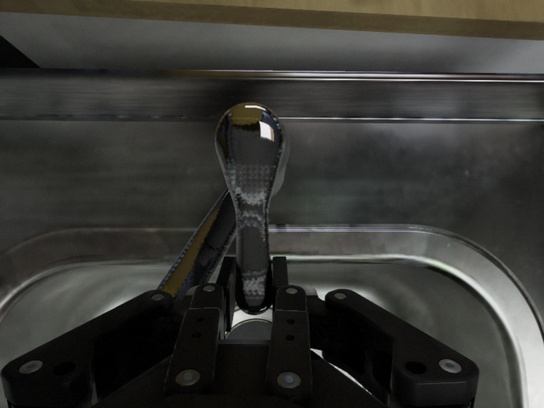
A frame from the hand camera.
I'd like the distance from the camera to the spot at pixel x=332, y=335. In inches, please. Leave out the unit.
5.8
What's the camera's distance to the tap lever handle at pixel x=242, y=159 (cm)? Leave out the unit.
19.7
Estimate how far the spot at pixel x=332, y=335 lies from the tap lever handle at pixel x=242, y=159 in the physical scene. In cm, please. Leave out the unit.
9.7
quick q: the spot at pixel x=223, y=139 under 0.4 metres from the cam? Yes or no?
yes
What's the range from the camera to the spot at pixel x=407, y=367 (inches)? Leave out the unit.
4.2
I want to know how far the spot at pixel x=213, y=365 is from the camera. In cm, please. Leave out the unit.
10.2
